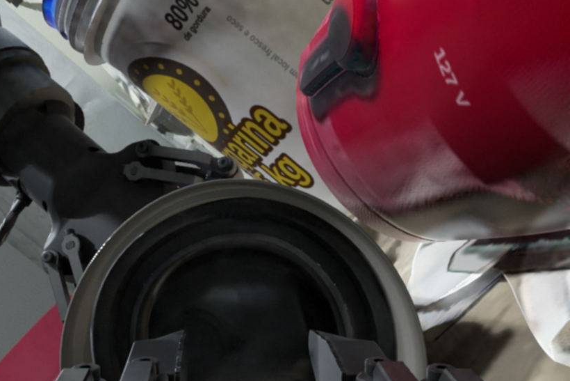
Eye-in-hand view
[request] Need the left-right offset of the spot at (x=304, y=340) wrt the fingertips. Answer in cm.
[reply] 2.0 cm to the right
[request] Along the direction of approach, how far does the spot at (x=172, y=148) lie ahead of the tips? Answer in cm.
[reply] roughly 17.4 cm
[request] Left or right of the claw is the spot at (x=123, y=70)?
[reply] left
